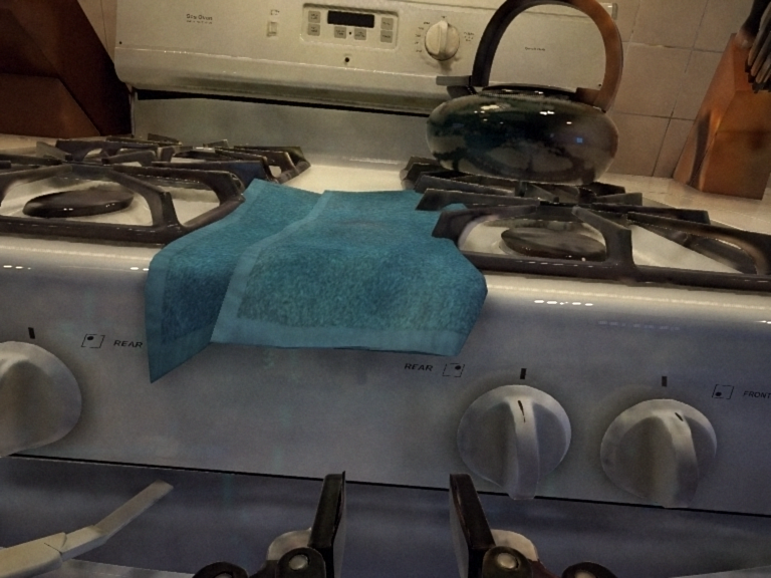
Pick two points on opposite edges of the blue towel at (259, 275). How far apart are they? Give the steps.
True span ≈ 16.3 cm
Opposite edges: (145, 286), (464, 257)
Apparent span = √((464 - 145)² + (286 - 257)²) = 320 px
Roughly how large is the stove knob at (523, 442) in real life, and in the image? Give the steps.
True span ≈ 5.4 cm
Opposite edges: (469, 406), (558, 465)
Apparent span = √((558 - 469)² + (465 - 406)²) = 107 px
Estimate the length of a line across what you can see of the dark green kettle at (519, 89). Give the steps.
True span ≈ 21.6 cm
Opposite edges: (436, 85), (616, 94)
Apparent span = √((616 - 436)² + (94 - 85)²) = 180 px
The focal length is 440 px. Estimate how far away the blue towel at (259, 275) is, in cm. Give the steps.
Distance from the camera = focal length · true span / apparent span = 440 · 16.3 / 320 = 22.4 cm
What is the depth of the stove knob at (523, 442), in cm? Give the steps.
Distance from the camera = focal length · true span / apparent span = 440 · 5.4 / 107 = 22.2 cm
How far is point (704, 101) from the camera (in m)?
0.68
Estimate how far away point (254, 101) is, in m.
0.71
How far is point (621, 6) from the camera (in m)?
0.73
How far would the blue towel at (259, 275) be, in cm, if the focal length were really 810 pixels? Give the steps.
Distance from the camera = focal length · true span / apparent span = 810 · 16.3 / 320 = 41.3 cm
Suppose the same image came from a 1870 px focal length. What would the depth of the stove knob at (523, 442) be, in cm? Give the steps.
Distance from the camera = focal length · true span / apparent span = 1870 · 5.4 / 107 = 94.4 cm
